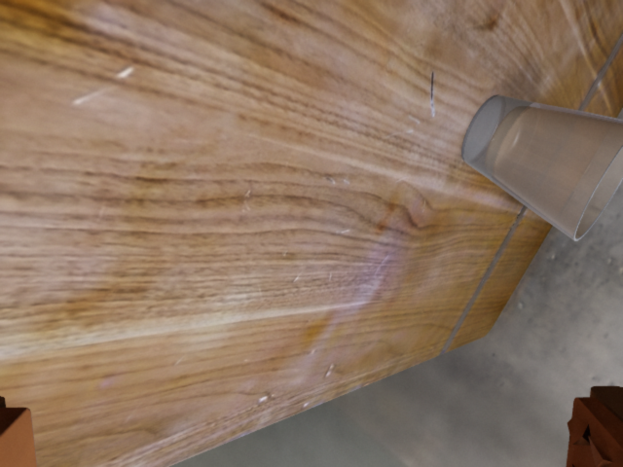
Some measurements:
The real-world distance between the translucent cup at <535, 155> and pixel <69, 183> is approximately 31 centimeters.
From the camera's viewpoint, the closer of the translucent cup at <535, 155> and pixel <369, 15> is pixel <369, 15>.
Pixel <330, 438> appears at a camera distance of 107 centimeters.
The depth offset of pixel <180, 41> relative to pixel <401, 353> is -40 centimeters.
